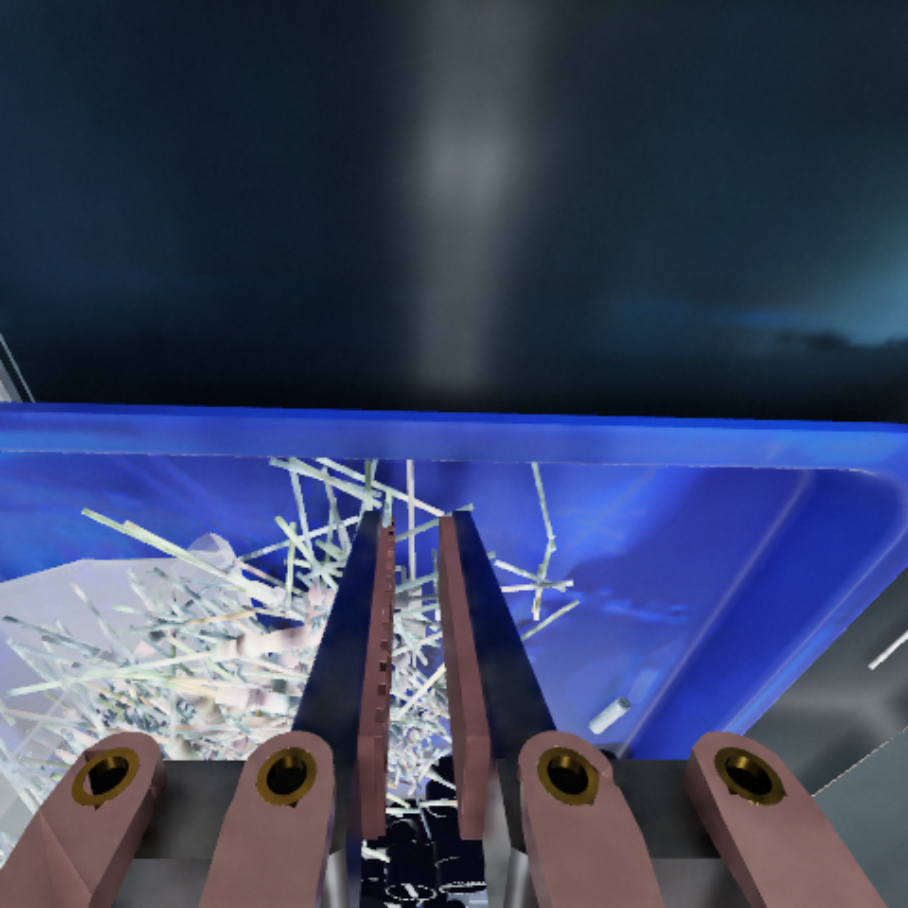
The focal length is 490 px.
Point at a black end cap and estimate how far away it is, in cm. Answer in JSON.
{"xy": [409, 886], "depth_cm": 23.9}
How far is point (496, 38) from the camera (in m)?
0.080
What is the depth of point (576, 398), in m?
0.120
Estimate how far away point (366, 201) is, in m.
0.095
